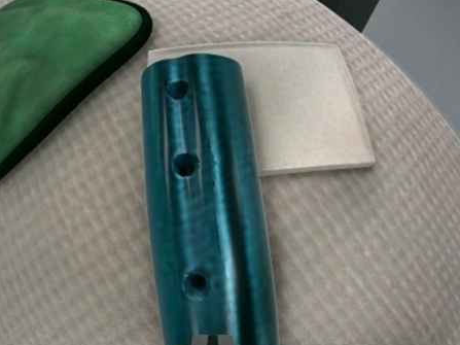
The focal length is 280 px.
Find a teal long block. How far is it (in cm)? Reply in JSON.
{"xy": [196, 261], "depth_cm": 12.0}
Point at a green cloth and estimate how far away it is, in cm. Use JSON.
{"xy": [59, 37], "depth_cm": 16.6}
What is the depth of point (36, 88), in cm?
15.7
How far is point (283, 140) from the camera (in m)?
0.152
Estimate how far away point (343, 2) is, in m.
0.280
